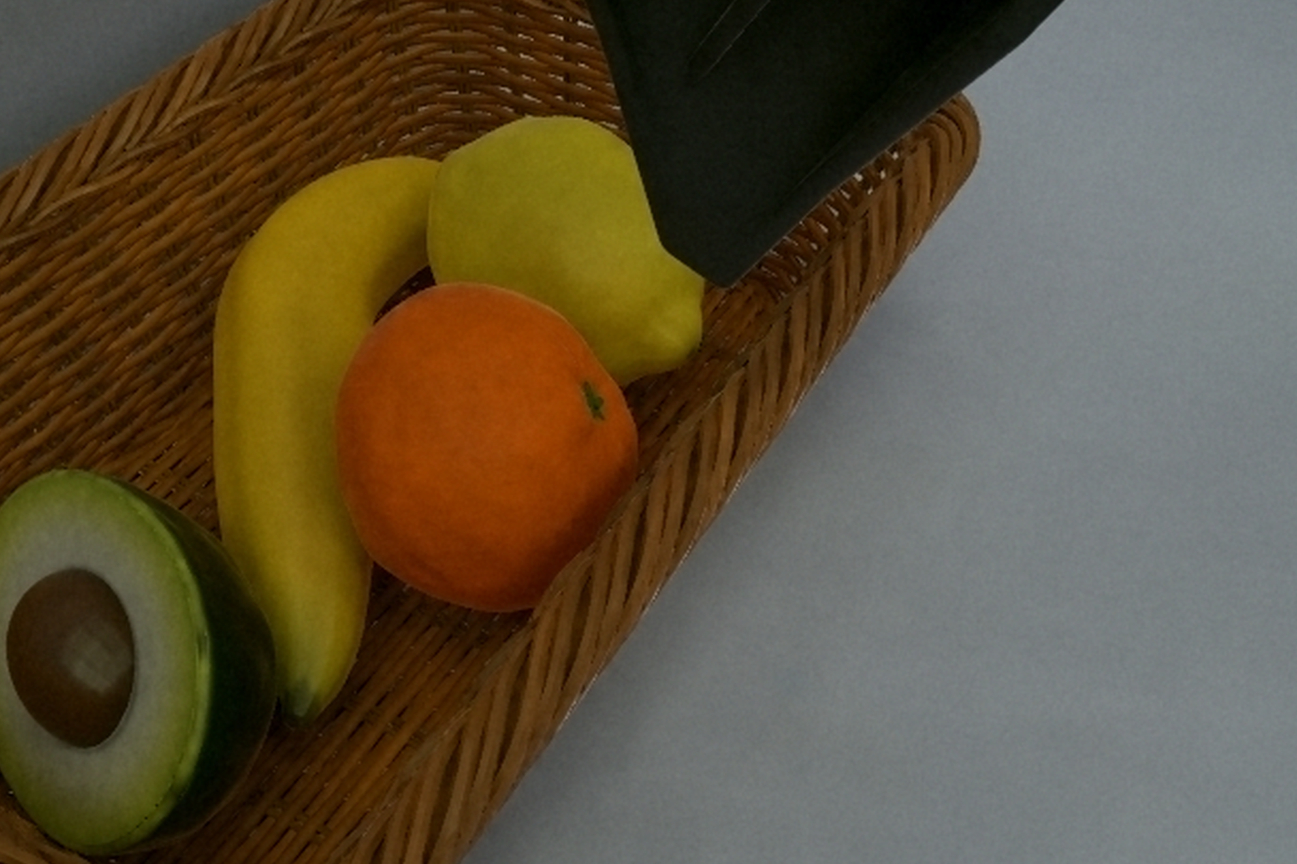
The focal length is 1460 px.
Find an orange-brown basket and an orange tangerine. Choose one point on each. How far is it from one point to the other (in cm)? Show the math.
Orange-brown basket: pixel (423, 798), depth ≈ 22.8 cm
Orange tangerine: pixel (483, 459), depth ≈ 29.0 cm
Offset in the image plane ≈ 5.0 cm
Depth offset = 29.0 - 22.8 = 6.2 cm
Total distance = sqrt(offset in the image plane^2 + depth offset^2) = sqrt(5.0^2 + 6.2^2) = 8.0 cm
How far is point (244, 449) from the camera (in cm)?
32.7
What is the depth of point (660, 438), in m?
0.380
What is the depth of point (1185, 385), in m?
0.402
